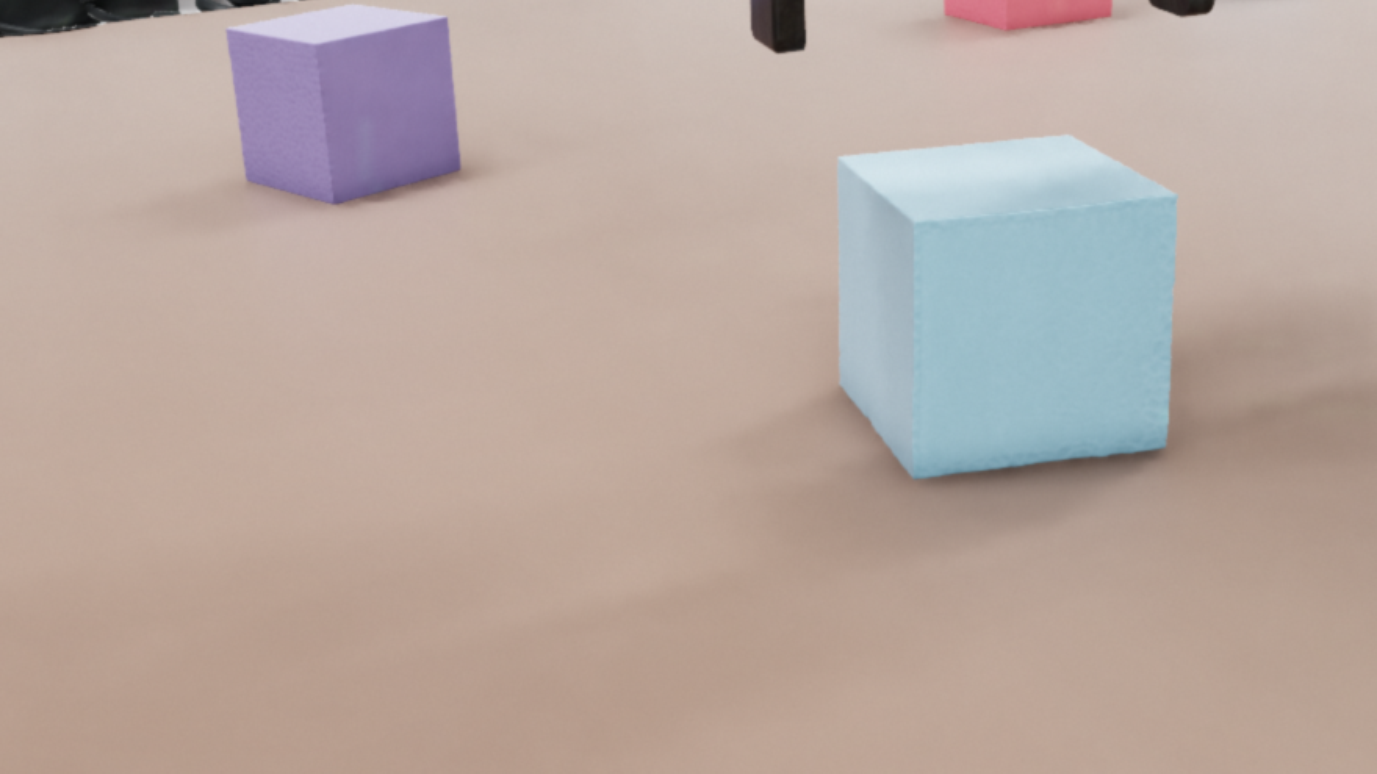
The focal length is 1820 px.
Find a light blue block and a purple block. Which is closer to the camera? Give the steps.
Light blue block: pixel (1006, 335), depth ≈ 39.5 cm
Purple block: pixel (359, 64), depth ≈ 65.5 cm
Compare the depths: 39.5 < 65.5
Closer: light blue block
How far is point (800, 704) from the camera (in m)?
0.319
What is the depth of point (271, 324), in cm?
53.6
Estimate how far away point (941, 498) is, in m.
0.394
